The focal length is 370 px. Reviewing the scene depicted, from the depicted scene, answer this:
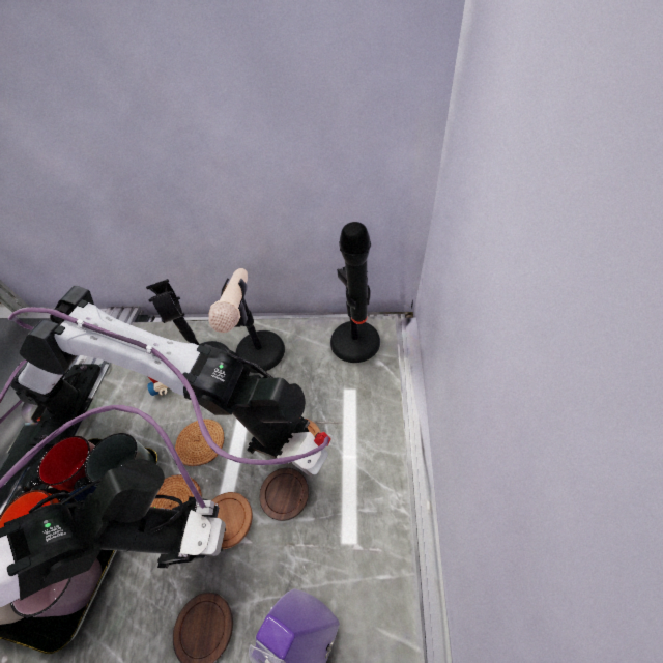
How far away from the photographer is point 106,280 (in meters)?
0.941

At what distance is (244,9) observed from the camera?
48.1cm

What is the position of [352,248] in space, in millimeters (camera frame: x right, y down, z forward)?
(32, -124, 547)

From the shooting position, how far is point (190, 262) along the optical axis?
0.869 meters

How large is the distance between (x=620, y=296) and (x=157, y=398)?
860 millimetres

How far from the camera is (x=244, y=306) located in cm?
75.2

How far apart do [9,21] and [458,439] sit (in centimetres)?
84.3

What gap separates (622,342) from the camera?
181mm

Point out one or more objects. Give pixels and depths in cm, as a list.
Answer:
- black microphone stand (363, 337): 86.1 cm
- dark brown coaster (197, 634): 55.8 cm
- red cup (51, 468): 68.3 cm
- purple metronome (307, 641): 43.1 cm

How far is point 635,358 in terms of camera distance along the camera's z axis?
17.1cm

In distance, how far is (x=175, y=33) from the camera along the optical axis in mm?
506

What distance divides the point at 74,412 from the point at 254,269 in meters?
0.506

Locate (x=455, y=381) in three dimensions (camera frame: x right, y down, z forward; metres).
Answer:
(0.176, 0.072, 0.524)

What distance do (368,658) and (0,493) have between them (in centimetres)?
74.6

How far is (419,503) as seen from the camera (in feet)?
2.162

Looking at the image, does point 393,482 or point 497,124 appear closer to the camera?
point 497,124

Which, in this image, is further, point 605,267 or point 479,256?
point 479,256

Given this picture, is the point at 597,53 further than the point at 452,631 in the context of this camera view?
No
